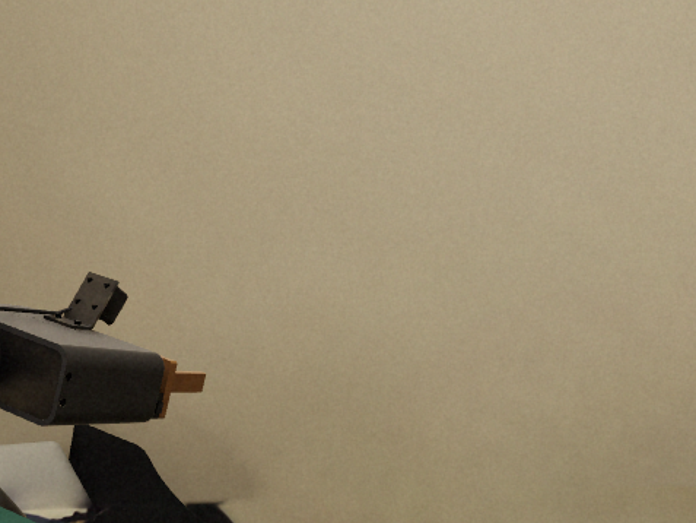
* **d(the point at (490, 411), the point at (337, 272)) (m):** 0.18
* **the point at (490, 411) depth estimate (m):** 1.22
* **depth to the point at (337, 272) (m):** 1.27
* **estimated depth of the point at (652, 190) (m):** 1.08
* **measured distance the point at (15, 230) to the point at (502, 304) (m):** 0.58
